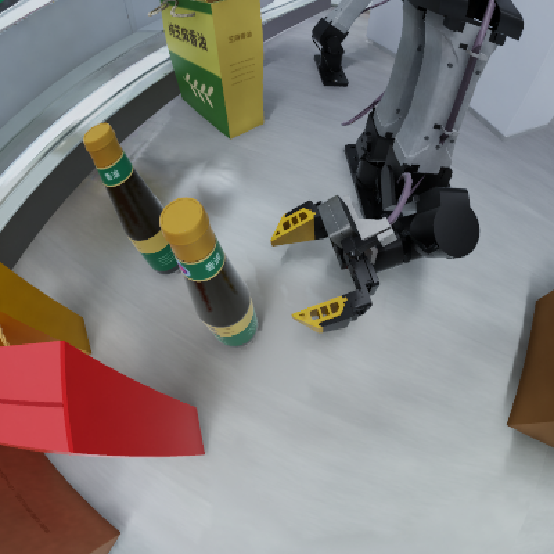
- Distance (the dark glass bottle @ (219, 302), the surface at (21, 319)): 241 millimetres
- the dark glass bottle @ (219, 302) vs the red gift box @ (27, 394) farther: the dark glass bottle
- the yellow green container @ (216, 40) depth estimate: 386 millimetres
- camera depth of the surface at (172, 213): 192 millimetres
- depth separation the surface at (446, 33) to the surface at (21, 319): 92 millimetres
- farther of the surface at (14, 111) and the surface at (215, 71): the surface at (14, 111)
